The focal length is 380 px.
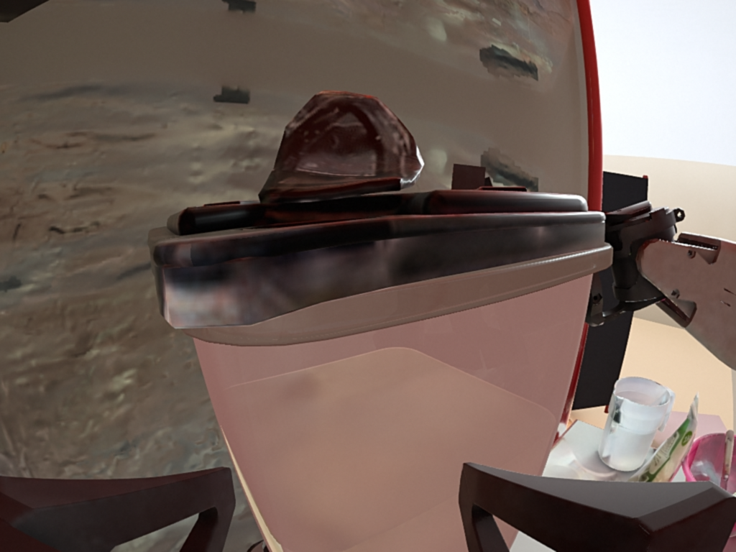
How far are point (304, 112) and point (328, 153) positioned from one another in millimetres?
23

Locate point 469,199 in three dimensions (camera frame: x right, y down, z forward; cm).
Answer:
(2.2, -1.7, 8.1)

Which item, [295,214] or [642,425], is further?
[642,425]

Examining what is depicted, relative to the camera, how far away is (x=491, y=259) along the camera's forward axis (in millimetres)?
81

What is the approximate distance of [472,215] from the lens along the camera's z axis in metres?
0.077

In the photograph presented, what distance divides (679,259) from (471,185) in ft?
0.505

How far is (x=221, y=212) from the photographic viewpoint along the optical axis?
0.312ft

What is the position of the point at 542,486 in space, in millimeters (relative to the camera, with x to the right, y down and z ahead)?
(31, 38, 57)

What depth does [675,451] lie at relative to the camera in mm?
431

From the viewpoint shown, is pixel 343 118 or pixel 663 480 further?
pixel 663 480

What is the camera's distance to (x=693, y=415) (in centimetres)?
42.7

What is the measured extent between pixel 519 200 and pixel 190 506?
4.33 inches

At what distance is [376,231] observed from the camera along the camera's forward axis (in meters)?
0.062

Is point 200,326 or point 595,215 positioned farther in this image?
point 595,215

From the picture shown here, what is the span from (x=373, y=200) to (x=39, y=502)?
0.102 meters

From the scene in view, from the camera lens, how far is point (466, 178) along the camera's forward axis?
244mm

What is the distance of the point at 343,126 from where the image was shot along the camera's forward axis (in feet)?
0.482

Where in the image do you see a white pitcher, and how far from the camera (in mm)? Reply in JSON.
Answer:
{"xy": [621, 440], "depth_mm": 567}
